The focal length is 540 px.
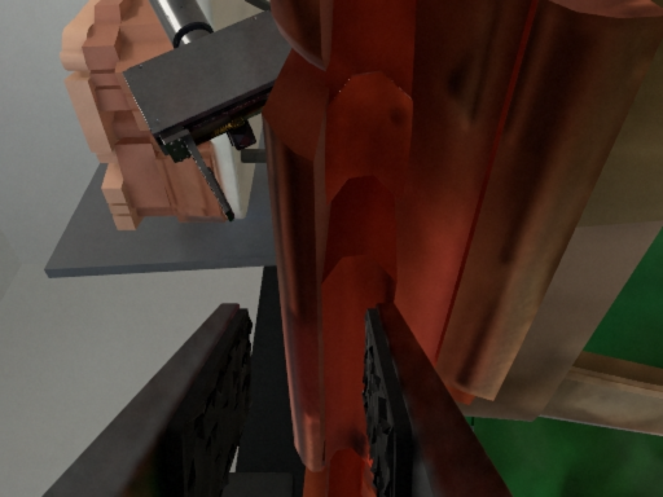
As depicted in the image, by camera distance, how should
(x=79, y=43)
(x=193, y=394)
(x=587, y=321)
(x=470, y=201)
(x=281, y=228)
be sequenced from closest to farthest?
(x=193, y=394), (x=281, y=228), (x=470, y=201), (x=587, y=321), (x=79, y=43)

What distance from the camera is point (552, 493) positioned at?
0.45 metres

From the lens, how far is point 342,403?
20.5 cm

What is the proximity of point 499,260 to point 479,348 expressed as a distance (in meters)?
0.04

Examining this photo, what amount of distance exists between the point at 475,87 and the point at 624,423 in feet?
0.89

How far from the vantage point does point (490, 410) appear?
29.5 centimetres

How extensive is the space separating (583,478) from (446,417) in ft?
1.46

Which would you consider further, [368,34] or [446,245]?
[446,245]

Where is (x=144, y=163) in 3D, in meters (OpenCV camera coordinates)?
(-0.355, -0.161, 1.020)

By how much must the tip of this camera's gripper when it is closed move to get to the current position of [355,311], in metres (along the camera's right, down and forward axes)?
(0.012, -0.005, 0.041)

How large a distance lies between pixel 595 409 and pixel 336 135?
25.9 centimetres

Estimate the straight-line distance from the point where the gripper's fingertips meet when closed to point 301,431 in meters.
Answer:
0.07

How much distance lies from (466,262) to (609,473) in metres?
0.36

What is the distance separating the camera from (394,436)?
2.54 inches

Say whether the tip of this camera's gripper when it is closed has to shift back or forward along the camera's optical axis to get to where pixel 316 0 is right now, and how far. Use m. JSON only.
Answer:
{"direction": "back", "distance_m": 0.025}

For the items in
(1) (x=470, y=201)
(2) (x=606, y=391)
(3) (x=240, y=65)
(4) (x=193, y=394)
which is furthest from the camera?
(3) (x=240, y=65)

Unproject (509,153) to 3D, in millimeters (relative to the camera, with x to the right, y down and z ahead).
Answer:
(42, -22, 126)

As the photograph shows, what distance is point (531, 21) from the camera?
0.346ft

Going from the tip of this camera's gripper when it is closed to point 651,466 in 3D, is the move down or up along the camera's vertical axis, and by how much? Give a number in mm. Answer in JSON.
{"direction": "down", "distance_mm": 138}

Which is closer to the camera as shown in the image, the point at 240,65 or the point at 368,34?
the point at 368,34

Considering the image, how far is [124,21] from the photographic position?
91.0 cm

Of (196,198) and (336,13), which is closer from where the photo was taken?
(336,13)

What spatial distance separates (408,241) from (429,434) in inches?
4.19

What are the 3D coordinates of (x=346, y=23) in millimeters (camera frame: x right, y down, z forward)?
(3, -52, 125)

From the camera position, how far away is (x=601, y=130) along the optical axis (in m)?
0.11

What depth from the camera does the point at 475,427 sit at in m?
0.53

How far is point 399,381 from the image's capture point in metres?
0.07
